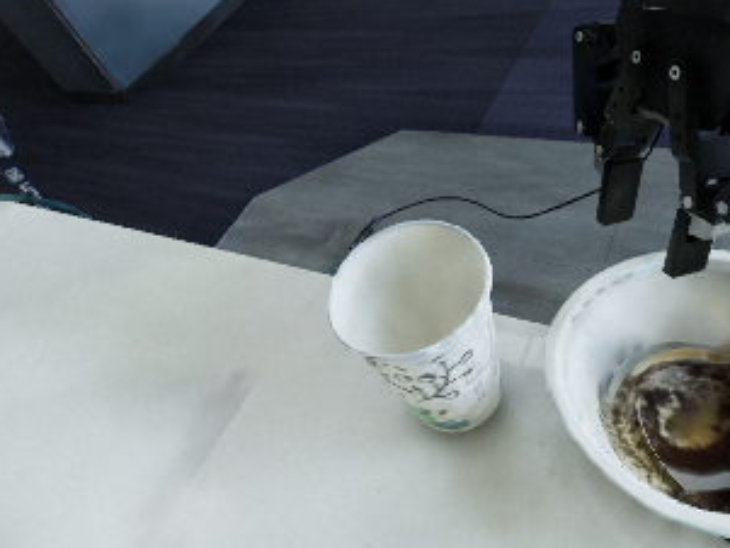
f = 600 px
Query: Give me the width of the paper cup near (430, 267), please.
[A] 1.1 centimeters
[B] 2.2 centimeters
[C] 4.2 centimeters
[D] 8.1 centimeters
Result: [D]
Query: What's the span of the paper cup near (430, 267) along its longest direction?
[A] 11.7 centimeters
[B] 6.6 centimeters
Result: [A]
